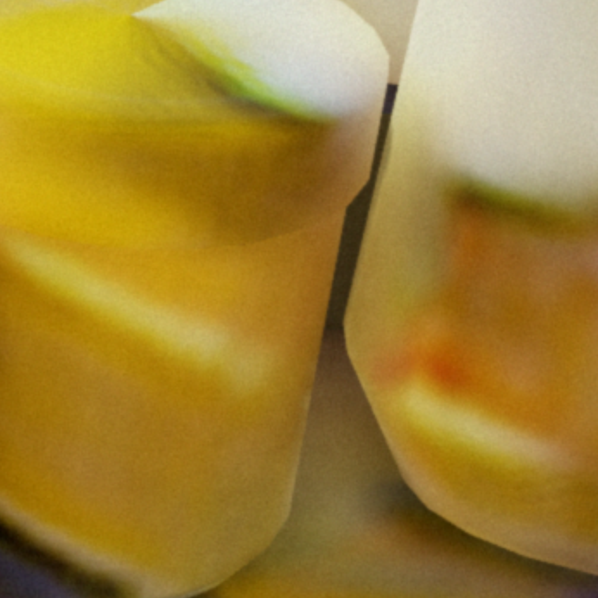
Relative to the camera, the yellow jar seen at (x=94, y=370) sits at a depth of three hundred thirty-two millimetres.
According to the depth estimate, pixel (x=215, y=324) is three hundred thirty-four millimetres from the camera.
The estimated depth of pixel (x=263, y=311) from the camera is three hundred forty millimetres.
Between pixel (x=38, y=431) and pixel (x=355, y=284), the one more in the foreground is pixel (x=38, y=431).
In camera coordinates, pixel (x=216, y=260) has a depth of three hundred twenty-seven millimetres.
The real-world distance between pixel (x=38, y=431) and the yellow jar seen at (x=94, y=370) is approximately sixteen millimetres.
